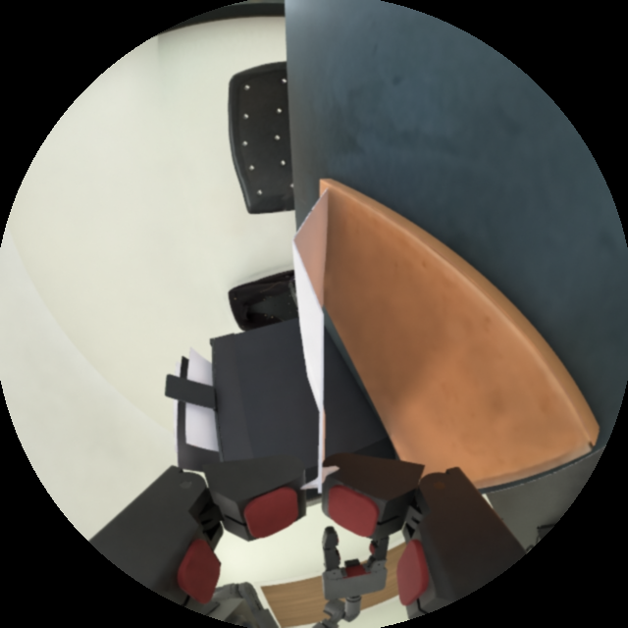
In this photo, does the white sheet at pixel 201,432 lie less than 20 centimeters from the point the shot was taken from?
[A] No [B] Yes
A
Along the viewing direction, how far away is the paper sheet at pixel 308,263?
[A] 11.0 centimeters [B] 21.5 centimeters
B
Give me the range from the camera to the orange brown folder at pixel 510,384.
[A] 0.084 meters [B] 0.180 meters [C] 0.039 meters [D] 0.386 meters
A
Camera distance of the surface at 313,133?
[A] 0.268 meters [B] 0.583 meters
A
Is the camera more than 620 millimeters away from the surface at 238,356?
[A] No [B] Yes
A
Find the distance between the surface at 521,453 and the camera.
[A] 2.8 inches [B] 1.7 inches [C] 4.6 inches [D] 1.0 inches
A
